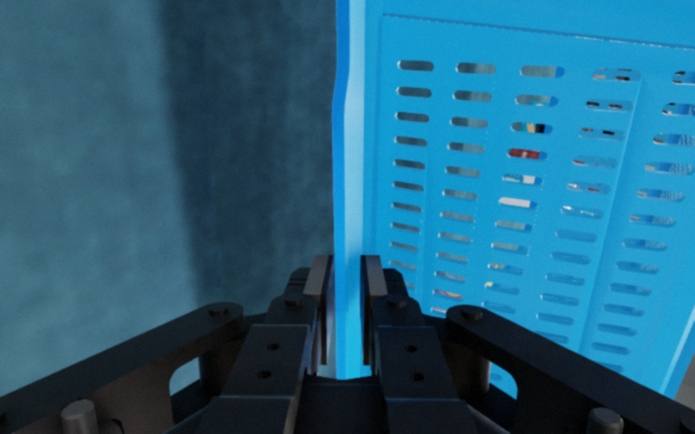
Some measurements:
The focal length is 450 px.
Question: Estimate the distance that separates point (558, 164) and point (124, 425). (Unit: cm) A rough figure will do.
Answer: 12 cm

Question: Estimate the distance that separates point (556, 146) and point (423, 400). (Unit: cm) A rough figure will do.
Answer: 8 cm

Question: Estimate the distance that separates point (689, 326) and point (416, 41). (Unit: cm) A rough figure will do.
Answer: 12 cm

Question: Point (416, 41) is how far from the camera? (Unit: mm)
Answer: 125 mm

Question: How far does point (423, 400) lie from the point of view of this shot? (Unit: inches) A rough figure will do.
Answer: 3 in

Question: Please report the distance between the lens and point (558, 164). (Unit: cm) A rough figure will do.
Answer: 12 cm

